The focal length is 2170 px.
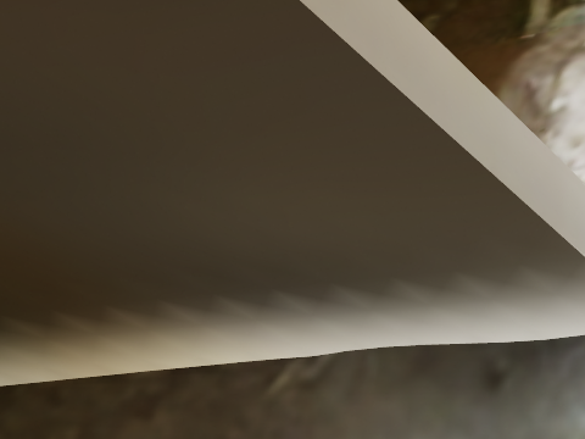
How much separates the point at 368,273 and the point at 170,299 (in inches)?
4.17

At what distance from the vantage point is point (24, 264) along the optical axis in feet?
3.086

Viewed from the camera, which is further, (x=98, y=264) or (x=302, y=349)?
(x=302, y=349)

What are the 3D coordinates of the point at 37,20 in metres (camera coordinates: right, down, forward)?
(-0.082, -0.064, 0.702)

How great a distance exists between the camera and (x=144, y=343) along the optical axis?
40.83 inches

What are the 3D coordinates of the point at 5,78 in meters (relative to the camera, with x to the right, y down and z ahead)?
(-0.098, -0.048, 0.750)

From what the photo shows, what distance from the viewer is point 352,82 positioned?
0.723m

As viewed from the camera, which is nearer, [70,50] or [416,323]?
[70,50]

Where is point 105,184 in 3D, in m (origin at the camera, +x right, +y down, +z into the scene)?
(-0.072, -0.013, 0.839)

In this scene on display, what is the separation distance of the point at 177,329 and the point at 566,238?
0.769ft

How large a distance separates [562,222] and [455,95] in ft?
0.339

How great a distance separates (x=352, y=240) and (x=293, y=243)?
0.026 m

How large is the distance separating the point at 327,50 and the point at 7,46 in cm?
10.8

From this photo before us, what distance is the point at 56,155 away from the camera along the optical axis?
0.814 m

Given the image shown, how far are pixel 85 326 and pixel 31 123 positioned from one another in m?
0.248

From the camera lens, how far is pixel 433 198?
818mm

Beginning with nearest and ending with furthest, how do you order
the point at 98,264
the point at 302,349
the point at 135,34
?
1. the point at 135,34
2. the point at 98,264
3. the point at 302,349

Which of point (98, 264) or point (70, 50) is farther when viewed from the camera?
point (98, 264)

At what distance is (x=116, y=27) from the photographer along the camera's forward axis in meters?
0.701

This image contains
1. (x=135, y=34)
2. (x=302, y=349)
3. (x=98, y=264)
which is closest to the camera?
(x=135, y=34)

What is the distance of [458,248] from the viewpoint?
2.846ft

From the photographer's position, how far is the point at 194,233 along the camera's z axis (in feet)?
2.894

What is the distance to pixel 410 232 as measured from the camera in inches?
33.69
